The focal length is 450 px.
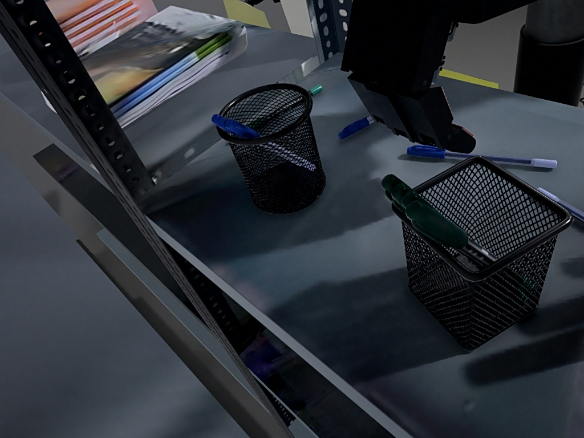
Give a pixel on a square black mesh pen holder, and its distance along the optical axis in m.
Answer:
(468, 314), 0.339 m

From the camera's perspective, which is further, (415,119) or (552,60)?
(552,60)

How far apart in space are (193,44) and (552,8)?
876mm

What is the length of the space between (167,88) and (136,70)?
0.183ft

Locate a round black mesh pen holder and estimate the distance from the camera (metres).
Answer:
[287, 183], 0.493 metres

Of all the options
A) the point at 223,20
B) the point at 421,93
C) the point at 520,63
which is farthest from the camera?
the point at 520,63

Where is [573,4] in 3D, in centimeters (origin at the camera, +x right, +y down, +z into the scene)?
(64.1, -48.7, 102.9)

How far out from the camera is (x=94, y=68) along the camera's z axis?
0.688 m

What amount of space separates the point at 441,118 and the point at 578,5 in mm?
955

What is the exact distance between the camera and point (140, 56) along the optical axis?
2.230 ft

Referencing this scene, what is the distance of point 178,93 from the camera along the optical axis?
0.680 metres

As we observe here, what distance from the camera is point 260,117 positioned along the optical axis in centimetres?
58.4

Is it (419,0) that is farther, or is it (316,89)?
(316,89)

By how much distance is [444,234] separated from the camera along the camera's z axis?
25.5cm

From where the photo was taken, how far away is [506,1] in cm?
32.3

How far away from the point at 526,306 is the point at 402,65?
0.193 metres

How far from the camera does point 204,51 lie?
650 mm

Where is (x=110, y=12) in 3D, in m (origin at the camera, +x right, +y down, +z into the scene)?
(-0.343, -0.389, 0.853)

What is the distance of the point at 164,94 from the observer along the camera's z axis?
640 millimetres
